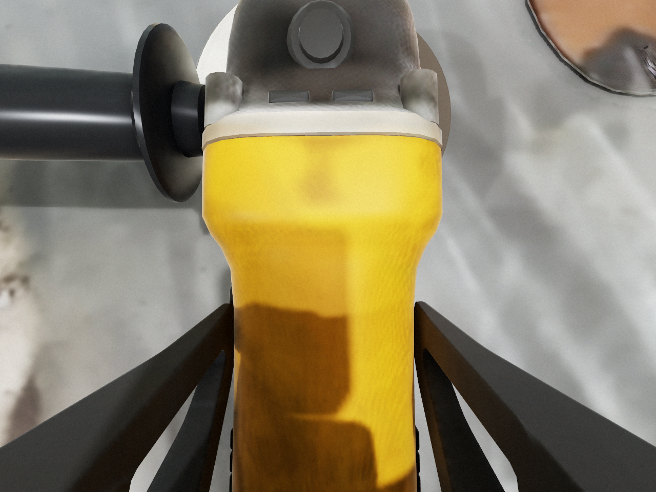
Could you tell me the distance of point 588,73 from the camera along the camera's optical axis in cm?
21.8

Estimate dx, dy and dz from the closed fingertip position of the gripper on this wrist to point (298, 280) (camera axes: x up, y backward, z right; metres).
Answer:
(0.015, 0.029, -0.006)

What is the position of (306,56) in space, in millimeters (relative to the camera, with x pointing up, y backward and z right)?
(53, -98, -6)

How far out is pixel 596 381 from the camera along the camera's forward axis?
0.184 meters

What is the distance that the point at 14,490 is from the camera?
44 millimetres

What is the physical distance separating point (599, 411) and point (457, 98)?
190mm

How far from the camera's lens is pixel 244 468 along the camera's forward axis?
0.299 ft

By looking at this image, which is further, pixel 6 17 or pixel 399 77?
pixel 6 17

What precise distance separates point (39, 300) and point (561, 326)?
281mm

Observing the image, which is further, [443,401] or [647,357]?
[647,357]

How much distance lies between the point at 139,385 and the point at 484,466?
0.084 meters

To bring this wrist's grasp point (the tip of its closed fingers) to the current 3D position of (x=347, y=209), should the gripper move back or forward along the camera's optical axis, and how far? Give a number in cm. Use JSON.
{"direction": "back", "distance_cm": 3.2}

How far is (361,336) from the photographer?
87 mm

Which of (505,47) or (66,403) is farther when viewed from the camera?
(505,47)

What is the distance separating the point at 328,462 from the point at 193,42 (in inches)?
9.59

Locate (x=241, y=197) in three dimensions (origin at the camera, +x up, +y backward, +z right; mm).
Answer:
(12, -86, -21)

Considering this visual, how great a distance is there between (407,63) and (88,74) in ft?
0.332

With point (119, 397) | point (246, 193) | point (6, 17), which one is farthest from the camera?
point (6, 17)

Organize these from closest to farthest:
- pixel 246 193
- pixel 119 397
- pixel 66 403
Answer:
pixel 119 397
pixel 246 193
pixel 66 403

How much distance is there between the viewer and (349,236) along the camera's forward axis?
87mm

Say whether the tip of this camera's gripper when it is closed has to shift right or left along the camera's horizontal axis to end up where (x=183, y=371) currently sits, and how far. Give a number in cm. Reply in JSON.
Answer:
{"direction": "left", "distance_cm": 3.0}

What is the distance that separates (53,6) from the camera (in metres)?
0.227

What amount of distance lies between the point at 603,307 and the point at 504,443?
17.7 centimetres

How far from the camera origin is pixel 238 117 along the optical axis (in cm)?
8.8

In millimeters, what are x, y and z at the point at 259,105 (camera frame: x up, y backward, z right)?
(37, -93, -18)

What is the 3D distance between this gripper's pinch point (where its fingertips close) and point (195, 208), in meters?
0.121

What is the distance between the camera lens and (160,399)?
0.217ft
